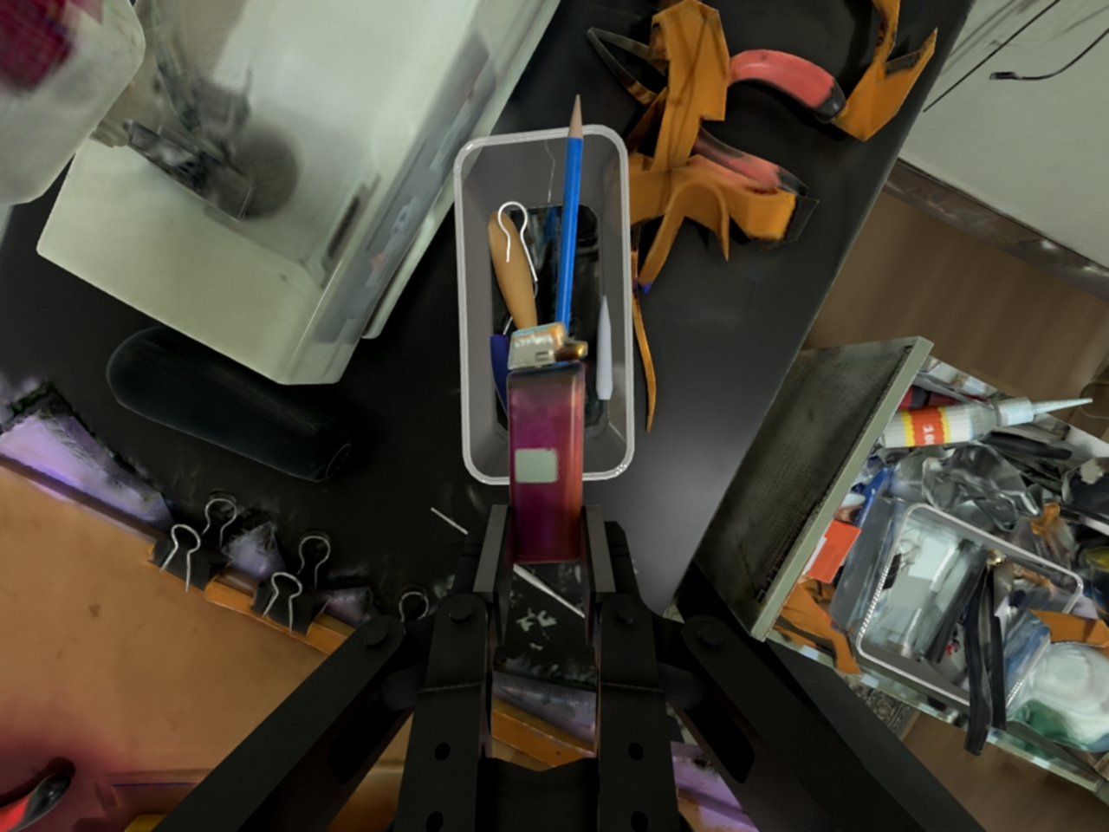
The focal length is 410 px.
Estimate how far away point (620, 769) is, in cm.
6.7
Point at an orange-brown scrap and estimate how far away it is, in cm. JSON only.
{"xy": [706, 59], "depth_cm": 20.3}
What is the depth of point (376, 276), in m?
0.194
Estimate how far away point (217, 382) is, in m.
0.206
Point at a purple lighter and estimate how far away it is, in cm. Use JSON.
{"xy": [554, 422], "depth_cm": 12.3}
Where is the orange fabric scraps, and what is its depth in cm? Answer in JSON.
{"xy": [696, 191], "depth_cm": 21.8}
